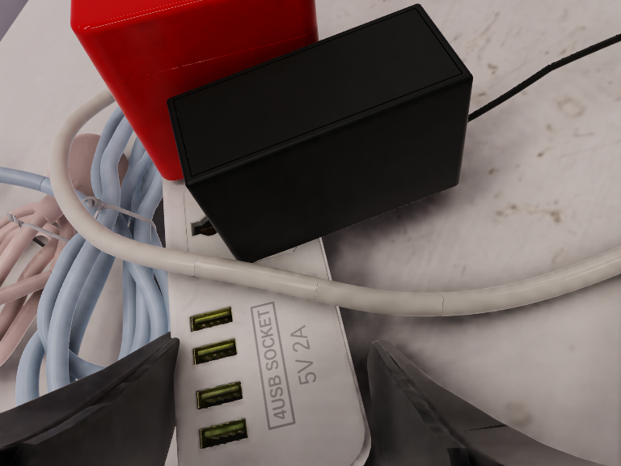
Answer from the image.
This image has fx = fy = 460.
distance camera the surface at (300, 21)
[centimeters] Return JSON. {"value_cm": 11.7}
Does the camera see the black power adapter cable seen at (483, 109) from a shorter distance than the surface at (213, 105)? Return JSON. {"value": false}
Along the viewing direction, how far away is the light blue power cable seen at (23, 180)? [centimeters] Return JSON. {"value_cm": 19.7}
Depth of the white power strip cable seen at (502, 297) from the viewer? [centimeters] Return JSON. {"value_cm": 12.8}
